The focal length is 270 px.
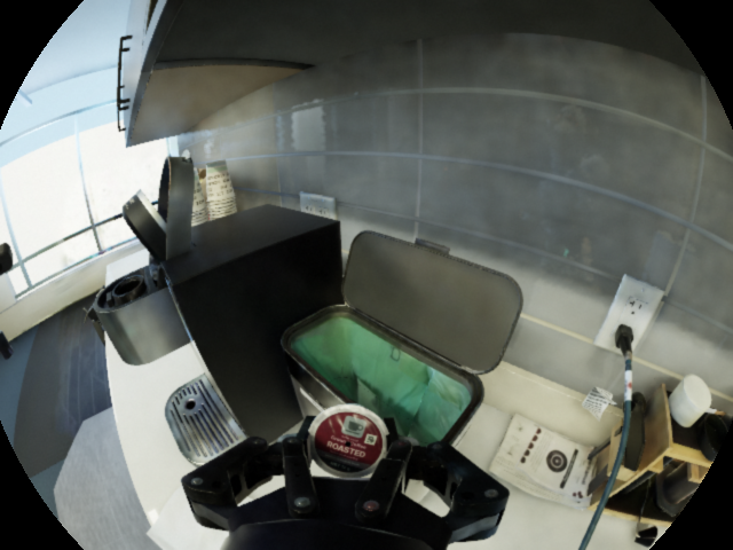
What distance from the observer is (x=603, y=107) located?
186 millimetres

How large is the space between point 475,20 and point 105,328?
1.964ft

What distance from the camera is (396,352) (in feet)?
1.11

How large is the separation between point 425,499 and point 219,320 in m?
0.38

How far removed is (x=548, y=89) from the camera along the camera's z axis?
8.81 inches

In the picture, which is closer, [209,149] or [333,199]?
[333,199]

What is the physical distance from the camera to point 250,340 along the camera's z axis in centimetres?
30.3

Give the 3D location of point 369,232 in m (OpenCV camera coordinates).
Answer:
(0.004, -0.056, 0.352)

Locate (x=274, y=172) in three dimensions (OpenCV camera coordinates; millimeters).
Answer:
(-241, -268, 649)

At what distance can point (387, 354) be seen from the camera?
34.9cm

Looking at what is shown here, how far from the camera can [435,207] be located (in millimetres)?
401

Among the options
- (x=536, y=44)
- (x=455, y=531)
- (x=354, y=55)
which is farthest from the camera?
(x=354, y=55)

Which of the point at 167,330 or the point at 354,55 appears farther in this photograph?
the point at 354,55

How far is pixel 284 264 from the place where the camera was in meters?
0.31

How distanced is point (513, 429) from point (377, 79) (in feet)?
2.12

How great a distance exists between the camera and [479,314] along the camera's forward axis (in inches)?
10.23

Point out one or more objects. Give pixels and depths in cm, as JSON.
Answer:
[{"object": "blue cord", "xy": [625, 331], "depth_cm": 23.4}, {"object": "white booklet", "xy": [525, 457], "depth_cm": 32.5}, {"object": "black coffee machine", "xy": [220, 261], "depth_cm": 25.3}]

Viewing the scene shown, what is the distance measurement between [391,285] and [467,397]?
0.531 ft
